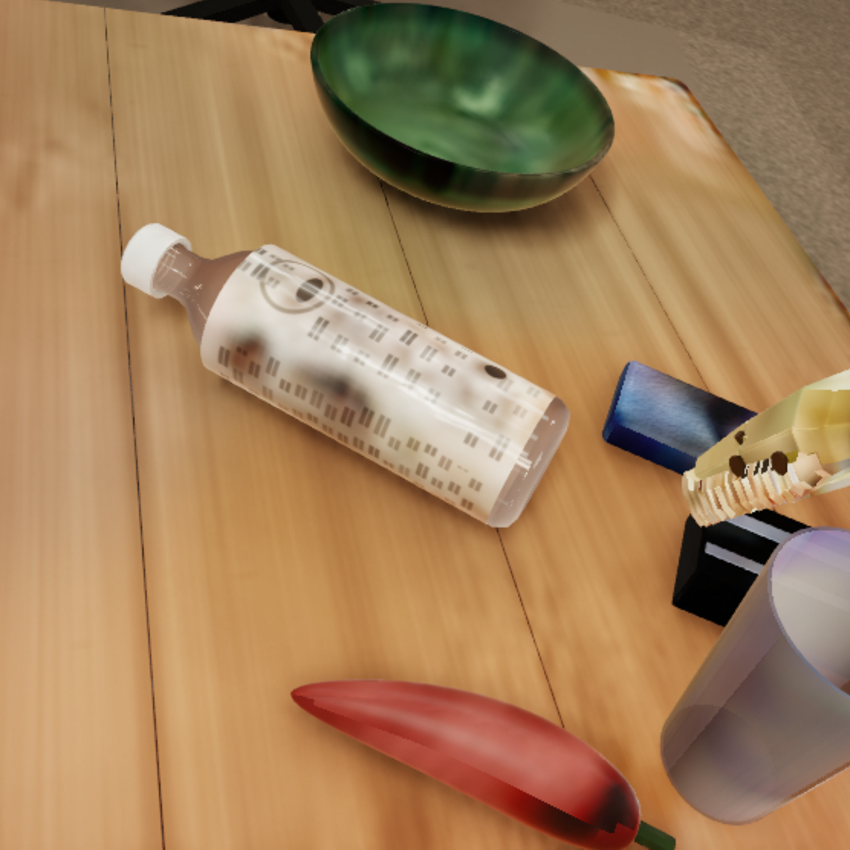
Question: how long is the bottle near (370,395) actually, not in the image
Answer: Approx. 20.1cm

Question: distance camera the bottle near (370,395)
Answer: Approx. 42.4cm

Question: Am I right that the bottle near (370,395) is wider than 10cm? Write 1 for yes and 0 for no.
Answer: 0

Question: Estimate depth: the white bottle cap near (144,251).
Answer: Approx. 45.5cm

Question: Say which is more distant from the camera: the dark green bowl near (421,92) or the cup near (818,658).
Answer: The dark green bowl

